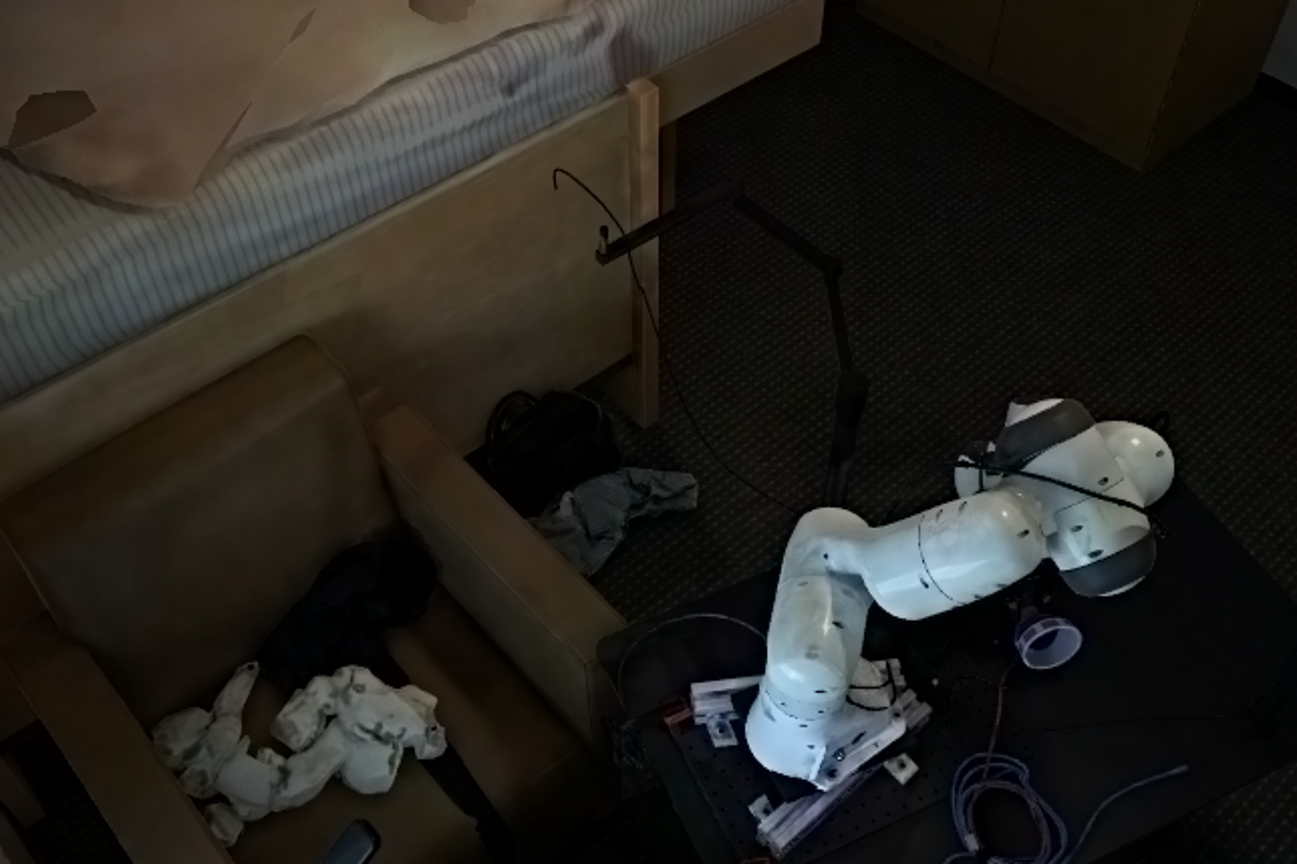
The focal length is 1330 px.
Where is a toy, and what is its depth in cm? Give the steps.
Location: (1042, 645)
Edge pixels: (1017, 624), (1071, 657)
Apparent size = √((1071 − 1017)² + (657 − 624)²) = 63 px
True size ≈ 8.9 cm
Depth = focal length × true size ÷ apparent size = 1330 × 8.9 ÷ 63 = 187.9 cm
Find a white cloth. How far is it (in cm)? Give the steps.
Location: (359, 756)
Edge pixels: (181, 774), (425, 690)
Apparent size = √((425 − 181)² + (774 − 690)²) = 258 px
True size ≈ 40.8 cm
Depth = focal length × true size ÷ apparent size = 1330 × 40.8 ÷ 258 = 210.3 cm
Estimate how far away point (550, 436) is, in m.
2.840
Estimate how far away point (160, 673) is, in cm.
218.0
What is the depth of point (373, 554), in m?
2.314
